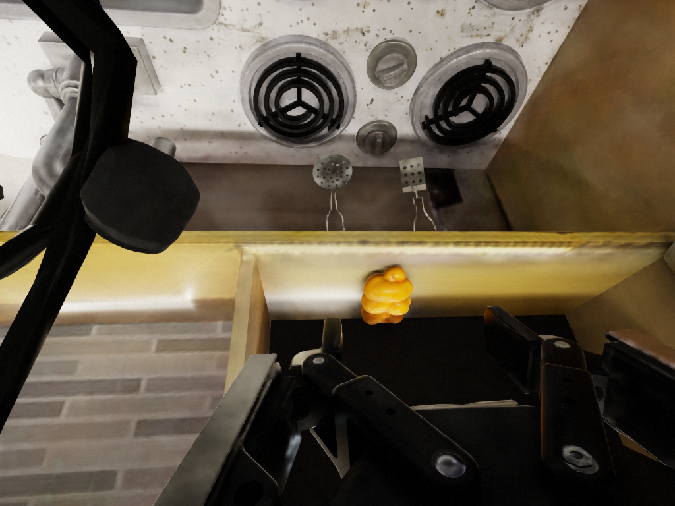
Q: How far off is point <361, 194> from whoever took this picture? Use cm.
A: 45.1
Q: 100cm: is the hob knob at <380, 143> farther than that from the camera?
A: No.
Q: Next: the hanging spatula at <411, 161> or point <339, 1>, which is closer to the camera?
A: point <339, 1>
Q: Quick one: depth of the round utensil at <320, 175>? Use cm.
A: 38.7
Q: what depth is point <470, 292> at
Use cm.
A: 28.7
Q: the depth at point <71, 124>? Use cm.
A: 28.2
Q: In the actual world, the round utensil at <320, 175> is how far from the hanging spatula at <411, 161>? Use cm.
A: 11.1
